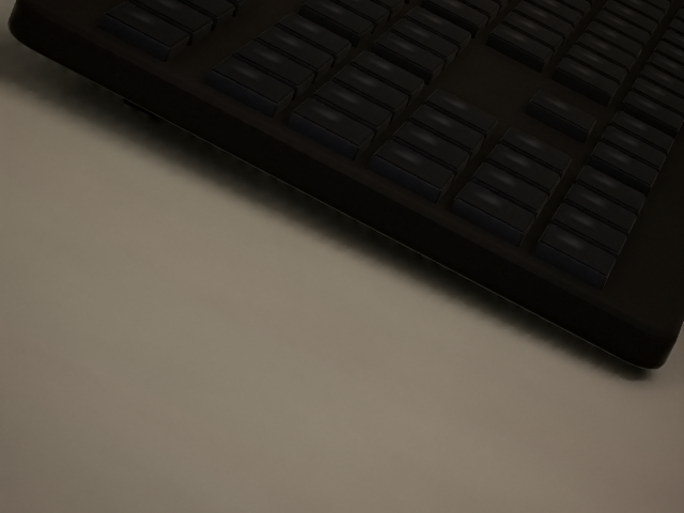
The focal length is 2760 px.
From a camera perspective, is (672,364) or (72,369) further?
(672,364)

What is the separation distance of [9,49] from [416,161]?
9.2cm

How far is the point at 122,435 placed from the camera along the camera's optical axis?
17.12 inches

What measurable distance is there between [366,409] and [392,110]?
5.09 inches

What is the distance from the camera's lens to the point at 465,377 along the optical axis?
0.521m

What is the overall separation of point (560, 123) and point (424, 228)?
0.110 metres

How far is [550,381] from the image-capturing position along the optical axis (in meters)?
0.538

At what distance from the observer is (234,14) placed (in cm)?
62.3

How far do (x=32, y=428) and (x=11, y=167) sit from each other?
4.38 inches

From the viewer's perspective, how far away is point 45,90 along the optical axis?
1.889 ft

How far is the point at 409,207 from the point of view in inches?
21.95

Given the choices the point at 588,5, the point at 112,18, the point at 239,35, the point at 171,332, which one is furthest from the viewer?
the point at 588,5

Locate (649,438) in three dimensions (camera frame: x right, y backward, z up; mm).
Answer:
(59, -531, -35)

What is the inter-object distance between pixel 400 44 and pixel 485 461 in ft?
0.614

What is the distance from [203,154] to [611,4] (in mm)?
250

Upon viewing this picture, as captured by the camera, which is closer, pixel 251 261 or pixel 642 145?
pixel 251 261

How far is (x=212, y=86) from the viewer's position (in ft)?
1.864

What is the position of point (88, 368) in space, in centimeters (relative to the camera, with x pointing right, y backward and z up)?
(-4.2, -45.3, -1.8)

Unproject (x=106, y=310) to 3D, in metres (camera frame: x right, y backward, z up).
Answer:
(-0.041, -0.479, -0.009)

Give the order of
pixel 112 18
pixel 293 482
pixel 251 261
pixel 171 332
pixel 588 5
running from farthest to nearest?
pixel 588 5 → pixel 112 18 → pixel 251 261 → pixel 171 332 → pixel 293 482

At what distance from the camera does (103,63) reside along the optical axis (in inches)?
22.19

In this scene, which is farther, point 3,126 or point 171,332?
point 3,126

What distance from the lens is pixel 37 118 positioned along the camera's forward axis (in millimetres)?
558
